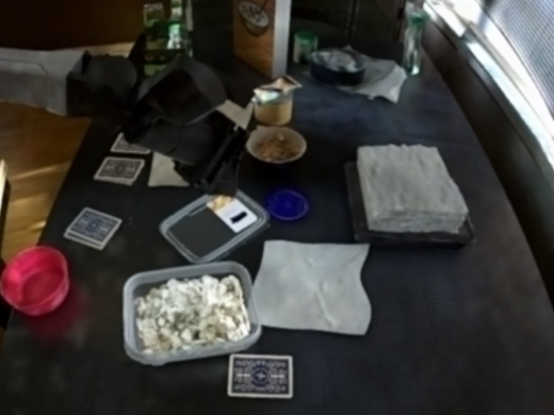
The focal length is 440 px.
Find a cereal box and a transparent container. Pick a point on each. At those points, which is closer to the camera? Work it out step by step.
Cereal box: at (263, 46), depth ~ 102.4 cm
Transparent container: at (141, 344), depth ~ 58.7 cm
Compare the depths: 58.7 < 102.4
Closer: transparent container
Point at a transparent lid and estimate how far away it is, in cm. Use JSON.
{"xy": [201, 241], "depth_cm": 73.5}
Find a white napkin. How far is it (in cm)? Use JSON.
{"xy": [304, 280], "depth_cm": 69.3}
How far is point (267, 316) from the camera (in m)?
0.65
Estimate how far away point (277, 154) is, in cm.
81.1
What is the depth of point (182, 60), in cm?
41.8
